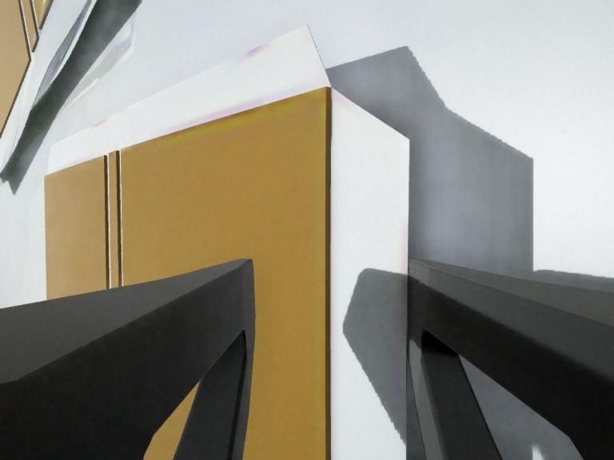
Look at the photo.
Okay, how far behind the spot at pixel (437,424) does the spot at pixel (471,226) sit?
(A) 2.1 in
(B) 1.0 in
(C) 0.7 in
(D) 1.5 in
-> D
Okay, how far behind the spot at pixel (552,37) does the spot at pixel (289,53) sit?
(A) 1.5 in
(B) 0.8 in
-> B
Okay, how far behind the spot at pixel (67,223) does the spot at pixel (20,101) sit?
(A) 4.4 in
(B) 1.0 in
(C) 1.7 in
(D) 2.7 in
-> C
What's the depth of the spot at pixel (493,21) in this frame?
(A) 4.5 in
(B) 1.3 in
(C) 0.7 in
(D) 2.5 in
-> A
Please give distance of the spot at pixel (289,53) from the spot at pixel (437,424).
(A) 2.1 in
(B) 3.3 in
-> B
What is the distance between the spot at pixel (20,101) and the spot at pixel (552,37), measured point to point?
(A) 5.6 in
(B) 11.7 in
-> B
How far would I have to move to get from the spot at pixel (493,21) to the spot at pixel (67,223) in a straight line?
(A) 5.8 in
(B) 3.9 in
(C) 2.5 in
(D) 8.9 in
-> D
